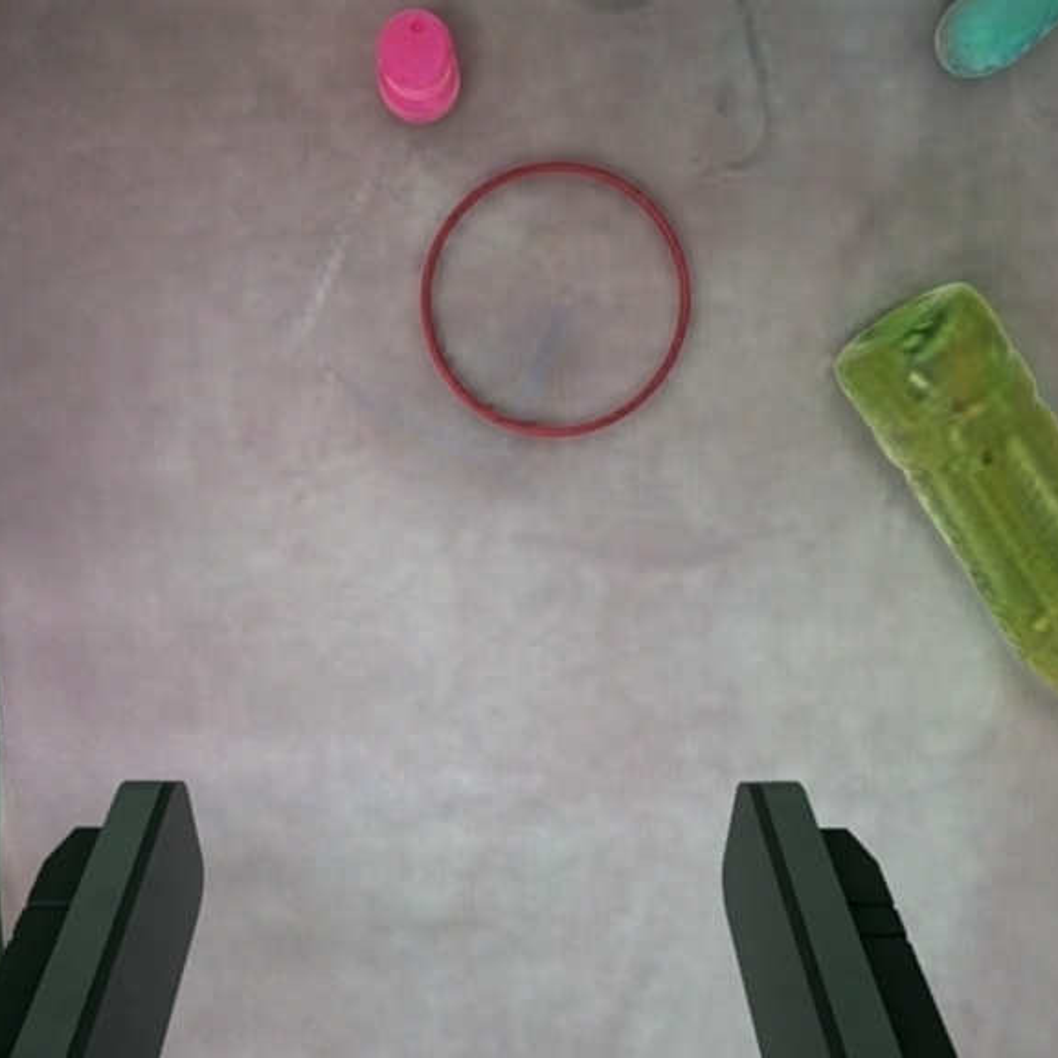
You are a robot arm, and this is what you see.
Question: Set the gripper width for the red ring: how wide is it in inches? Round it. Leave out the unit.
Answer: 5

Question: Could you work out the distance between the bottle at (x=945, y=366) and the small pink cylinder at (x=405, y=63) in inches? Round it. Leave out the unit.
Answer: 9

Question: Which is nearer in depth, the red ring or the small pink cylinder?
Answer: small pink cylinder

Question: What's the camera's distance to the bottle at (x=945, y=366) in inches? Round it. Leave out the unit.
Answer: 15

